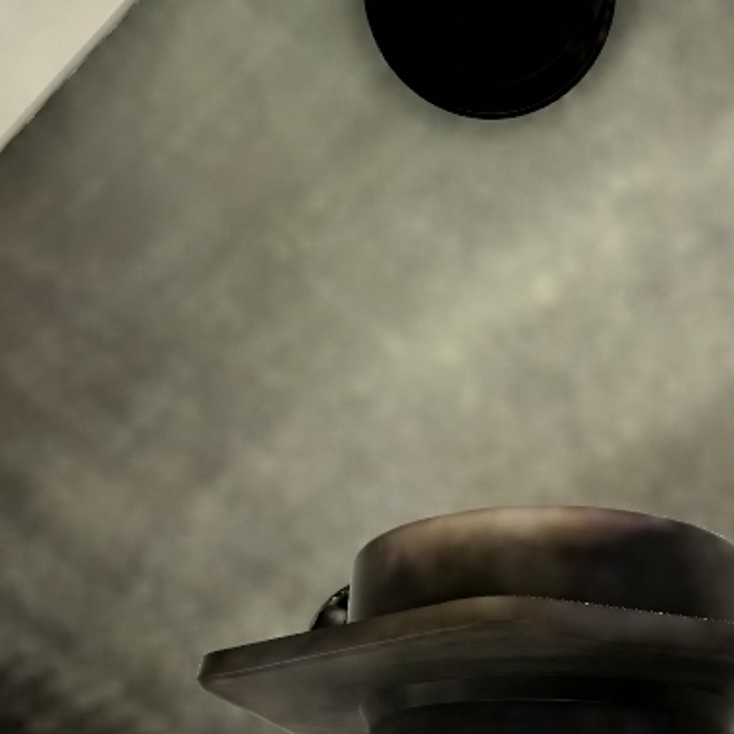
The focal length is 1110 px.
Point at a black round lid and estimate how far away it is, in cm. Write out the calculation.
Pixel: (462, 35)
Opposite edges: (365, 10), (614, 10)
Apparent size = 614 - 365 = 249 px
Real size ≈ 7.0 cm
Depth = focal length · real size / apparent size = 1110 · 7.0 / 249 = 31.2 cm
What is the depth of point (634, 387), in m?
0.424
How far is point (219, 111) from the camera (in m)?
0.346
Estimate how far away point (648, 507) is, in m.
0.466
